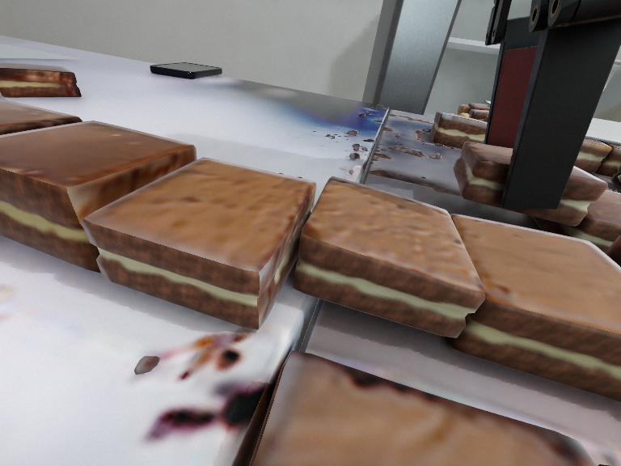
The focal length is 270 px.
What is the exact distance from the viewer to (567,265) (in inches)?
3.71

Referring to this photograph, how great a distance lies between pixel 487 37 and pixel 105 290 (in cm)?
24.4

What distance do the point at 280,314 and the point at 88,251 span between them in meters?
0.063

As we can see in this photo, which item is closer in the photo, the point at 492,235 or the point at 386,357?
the point at 386,357

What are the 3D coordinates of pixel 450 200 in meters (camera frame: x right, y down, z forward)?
(0.098, -0.023, 0.192)

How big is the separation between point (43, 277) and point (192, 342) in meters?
0.056

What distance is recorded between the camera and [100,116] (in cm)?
23.4

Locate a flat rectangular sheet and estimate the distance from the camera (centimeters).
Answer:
(9, 52), 45.6 centimeters

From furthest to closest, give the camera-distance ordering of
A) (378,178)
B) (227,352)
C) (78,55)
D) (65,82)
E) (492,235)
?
(78,55)
(65,82)
(378,178)
(492,235)
(227,352)

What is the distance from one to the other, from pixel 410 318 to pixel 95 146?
0.126 m

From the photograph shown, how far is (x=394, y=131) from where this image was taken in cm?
35.8

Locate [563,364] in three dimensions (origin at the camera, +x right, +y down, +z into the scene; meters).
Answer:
(0.073, 0.038, 0.079)

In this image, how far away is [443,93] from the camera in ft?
5.132

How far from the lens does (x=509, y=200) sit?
0.453 feet

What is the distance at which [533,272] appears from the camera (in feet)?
0.291

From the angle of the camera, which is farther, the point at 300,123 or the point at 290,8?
the point at 290,8

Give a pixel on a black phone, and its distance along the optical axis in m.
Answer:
(188,68), 0.516 m

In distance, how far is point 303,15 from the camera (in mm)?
1570

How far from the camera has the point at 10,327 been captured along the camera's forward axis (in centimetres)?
7.2
